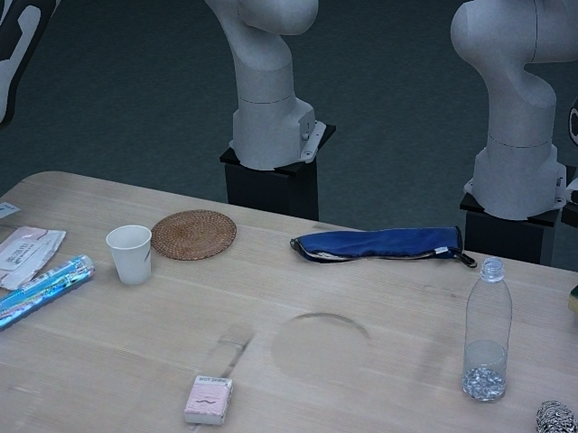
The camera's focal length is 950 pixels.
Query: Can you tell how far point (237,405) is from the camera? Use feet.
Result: 4.4
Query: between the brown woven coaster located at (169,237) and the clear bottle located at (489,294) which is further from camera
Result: brown woven coaster
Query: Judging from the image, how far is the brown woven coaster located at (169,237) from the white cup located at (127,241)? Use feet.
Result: 0.3
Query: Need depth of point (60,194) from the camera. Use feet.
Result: 6.1
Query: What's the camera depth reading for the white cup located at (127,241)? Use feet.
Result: 5.3
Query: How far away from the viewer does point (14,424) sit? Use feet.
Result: 4.4
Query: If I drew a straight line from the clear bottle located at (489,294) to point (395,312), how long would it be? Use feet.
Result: 0.9
